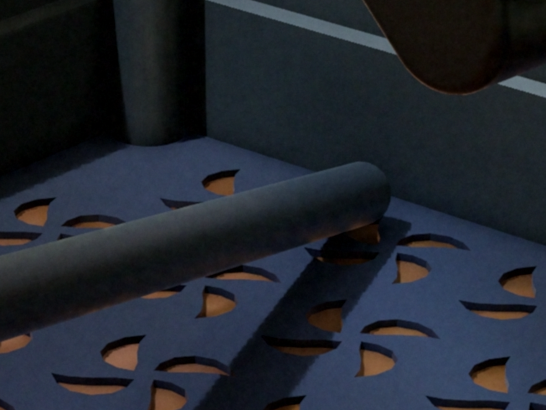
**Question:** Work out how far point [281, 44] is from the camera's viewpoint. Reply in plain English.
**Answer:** Looking through the camera, point [281, 44] is about 583 millimeters away.

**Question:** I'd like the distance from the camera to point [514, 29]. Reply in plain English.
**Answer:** The range from the camera to point [514, 29] is 278 millimeters.

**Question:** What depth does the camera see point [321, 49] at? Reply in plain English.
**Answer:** The picture puts point [321, 49] at a depth of 577 millimeters.

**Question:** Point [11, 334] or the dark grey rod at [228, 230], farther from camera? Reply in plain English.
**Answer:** Between point [11, 334] and the dark grey rod at [228, 230], the one lying at greater depth is the dark grey rod at [228, 230].

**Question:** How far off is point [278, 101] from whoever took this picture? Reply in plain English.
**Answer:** The z-distance from the camera to point [278, 101] is 588 millimeters.

